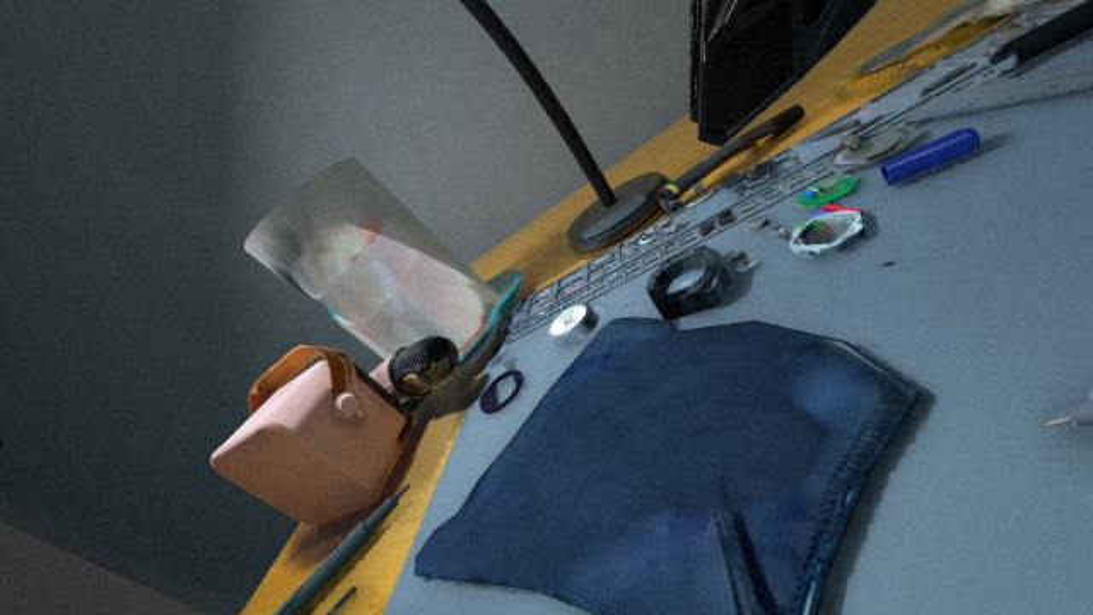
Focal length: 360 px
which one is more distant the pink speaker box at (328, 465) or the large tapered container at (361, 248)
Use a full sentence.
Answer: For the pink speaker box at (328, 465) versus the large tapered container at (361, 248), the deeper object is the large tapered container.
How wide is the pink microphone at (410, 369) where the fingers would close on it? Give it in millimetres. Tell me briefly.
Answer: The pink microphone at (410, 369) measures 35mm across.
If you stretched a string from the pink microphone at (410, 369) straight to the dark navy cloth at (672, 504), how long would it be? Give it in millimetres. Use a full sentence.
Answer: A straight line from the pink microphone at (410, 369) to the dark navy cloth at (672, 504) would be 184mm long.
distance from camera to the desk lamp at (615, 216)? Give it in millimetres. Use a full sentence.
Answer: The range from the camera to the desk lamp at (615, 216) is 307mm.
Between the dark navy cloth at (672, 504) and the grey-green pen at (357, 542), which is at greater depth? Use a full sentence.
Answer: Out of the dark navy cloth at (672, 504) and the grey-green pen at (357, 542), the one further from the camera is the grey-green pen.
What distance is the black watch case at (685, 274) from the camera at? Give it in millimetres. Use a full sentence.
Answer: In this image, the depth of the black watch case at (685, 274) is roughly 205mm.
